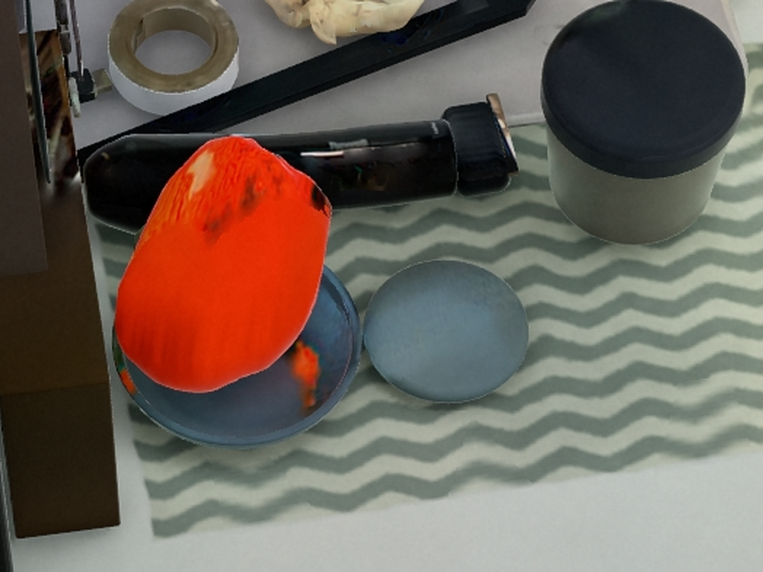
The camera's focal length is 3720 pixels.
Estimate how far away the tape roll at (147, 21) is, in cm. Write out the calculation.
Actual span ≈ 5.5 cm
Edge pixels: (109, 57), (238, 57)
Span in pixels = 238 - 109 = 129 px
Depth = focal length × actual span / span in pixels = 3720 × 5.5 / 129 = 158.6 cm
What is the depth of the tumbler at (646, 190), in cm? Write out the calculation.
Actual span ≈ 6.7 cm
Edge pixels: (549, 179), (708, 198)
Span in pixels = √((708 - 549)² + (198 - 179)²) = 160 px
Depth = focal length × actual span / span in pixels = 3720 × 6.7 / 160 = 155.8 cm
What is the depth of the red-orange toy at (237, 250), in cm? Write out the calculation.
Actual span ≈ 10.1 cm
Edge pixels: (157, 382), (290, 165)
Span in pixels = √((290 - 157)² + (382 - 165)²) = 255 px
Depth = focal length × actual span / span in pixels = 3720 × 10.1 / 255 = 147.3 cm
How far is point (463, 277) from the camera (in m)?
1.535
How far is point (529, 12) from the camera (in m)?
1.616
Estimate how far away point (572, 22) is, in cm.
151.9
